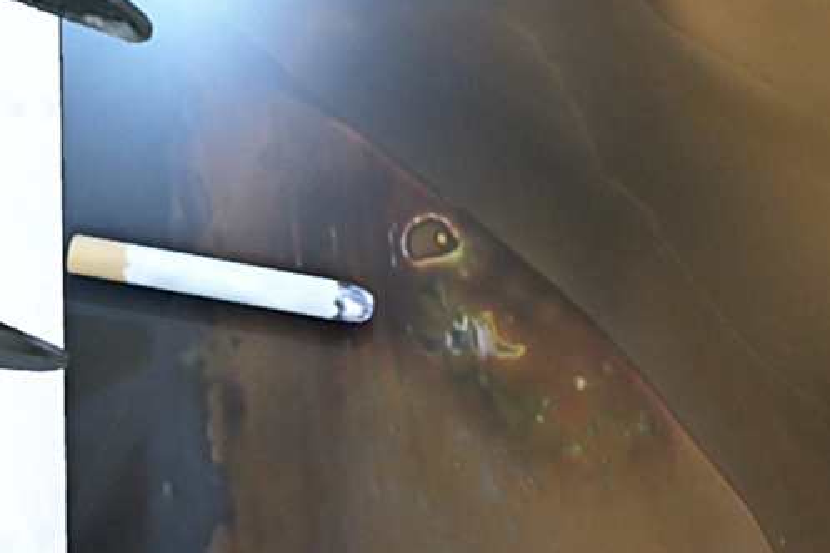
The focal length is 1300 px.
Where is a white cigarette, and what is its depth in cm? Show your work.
Position in the image: (189, 272)
Opposite edges: (68, 252), (372, 307)
Size in pixels = sqrt((372 - 68)^2 + (307 - 252)^2) = 309 px
True size ≈ 6.6 cm
Depth = focal length * true size / size in pixels = 1300 * 6.6 / 309 = 27.8 cm
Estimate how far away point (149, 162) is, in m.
0.301
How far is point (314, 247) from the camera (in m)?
0.297
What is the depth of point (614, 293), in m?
0.306
